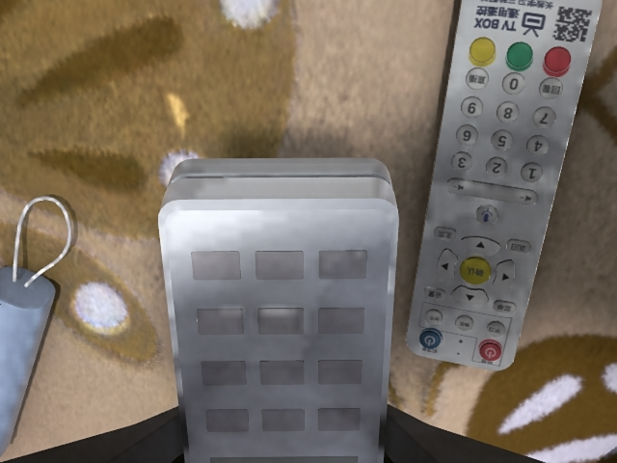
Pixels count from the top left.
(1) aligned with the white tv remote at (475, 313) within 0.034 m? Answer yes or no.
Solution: no
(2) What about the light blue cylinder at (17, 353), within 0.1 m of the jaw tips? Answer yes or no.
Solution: no
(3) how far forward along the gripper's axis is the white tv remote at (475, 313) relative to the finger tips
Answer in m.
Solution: roughly 0.089 m
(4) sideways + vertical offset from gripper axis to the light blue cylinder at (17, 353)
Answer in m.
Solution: 0.129 m to the left; 0.044 m down
